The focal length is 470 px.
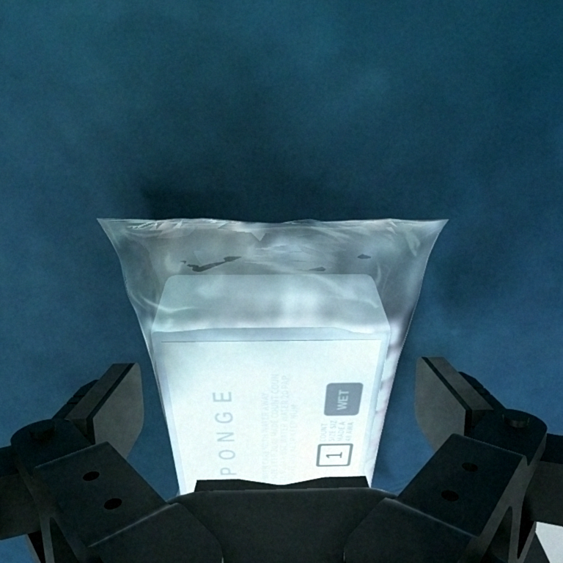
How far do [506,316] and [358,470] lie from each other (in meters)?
0.078

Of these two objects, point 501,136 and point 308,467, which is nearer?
point 501,136

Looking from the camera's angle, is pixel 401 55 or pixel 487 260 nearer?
pixel 401 55

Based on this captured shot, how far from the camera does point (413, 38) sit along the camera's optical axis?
0.118 meters

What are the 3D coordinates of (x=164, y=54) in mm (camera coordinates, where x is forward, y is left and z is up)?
(119, 30, 58)

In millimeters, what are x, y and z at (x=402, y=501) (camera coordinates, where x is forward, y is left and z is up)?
(68, -18, -32)

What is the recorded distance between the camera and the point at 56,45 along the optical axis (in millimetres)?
117

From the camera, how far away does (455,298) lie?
166 millimetres

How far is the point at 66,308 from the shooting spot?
0.163 metres

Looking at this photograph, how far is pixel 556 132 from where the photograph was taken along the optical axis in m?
0.133

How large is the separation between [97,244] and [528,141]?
13.4 cm

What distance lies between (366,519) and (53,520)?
0.170 ft

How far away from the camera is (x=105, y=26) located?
115 millimetres

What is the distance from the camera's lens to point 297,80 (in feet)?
0.404

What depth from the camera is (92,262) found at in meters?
0.153

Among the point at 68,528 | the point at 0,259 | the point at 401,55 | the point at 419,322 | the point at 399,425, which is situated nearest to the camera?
the point at 68,528

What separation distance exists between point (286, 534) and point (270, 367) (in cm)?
6.8
